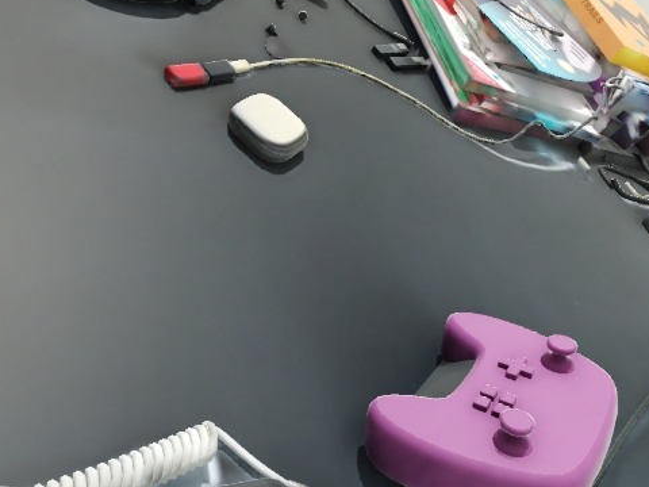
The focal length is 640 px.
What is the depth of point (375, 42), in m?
0.722
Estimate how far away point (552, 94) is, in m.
0.764
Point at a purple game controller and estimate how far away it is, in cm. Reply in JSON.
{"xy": [556, 405], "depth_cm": 36.5}
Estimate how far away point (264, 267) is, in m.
0.432
